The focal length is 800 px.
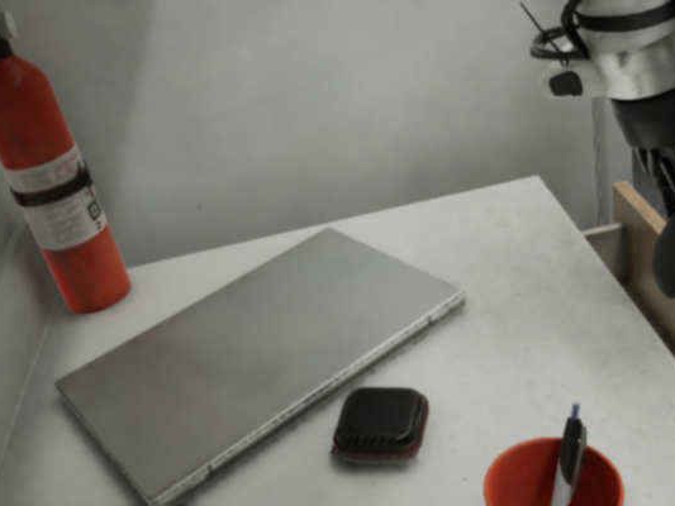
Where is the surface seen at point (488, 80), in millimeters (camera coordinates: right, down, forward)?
(192, -220, 1022)

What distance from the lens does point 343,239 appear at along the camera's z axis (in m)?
0.939

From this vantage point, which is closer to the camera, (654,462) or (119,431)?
(654,462)

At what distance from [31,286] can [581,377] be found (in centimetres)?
61.6

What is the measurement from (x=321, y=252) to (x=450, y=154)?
25.7 cm

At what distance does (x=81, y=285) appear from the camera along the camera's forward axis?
36.61 inches

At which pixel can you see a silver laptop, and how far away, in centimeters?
(332,283), 86.3 centimeters

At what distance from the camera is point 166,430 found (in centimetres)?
71.6

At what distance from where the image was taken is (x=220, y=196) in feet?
3.489

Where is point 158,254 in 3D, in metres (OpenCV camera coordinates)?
(-0.244, 0.003, 1.097)

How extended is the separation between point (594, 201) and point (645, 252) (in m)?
0.172

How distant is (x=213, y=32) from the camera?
3.132 ft

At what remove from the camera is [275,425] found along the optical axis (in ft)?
2.301

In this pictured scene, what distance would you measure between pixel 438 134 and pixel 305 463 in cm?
52.6

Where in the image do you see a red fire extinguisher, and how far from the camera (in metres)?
(12, 80), 0.815 metres

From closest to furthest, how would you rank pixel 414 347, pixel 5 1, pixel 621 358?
pixel 621 358 < pixel 414 347 < pixel 5 1

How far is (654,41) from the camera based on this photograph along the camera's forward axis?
59.8 centimetres

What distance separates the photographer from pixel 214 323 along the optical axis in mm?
846

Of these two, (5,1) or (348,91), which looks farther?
(348,91)

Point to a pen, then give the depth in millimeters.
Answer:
(561, 491), 504 millimeters
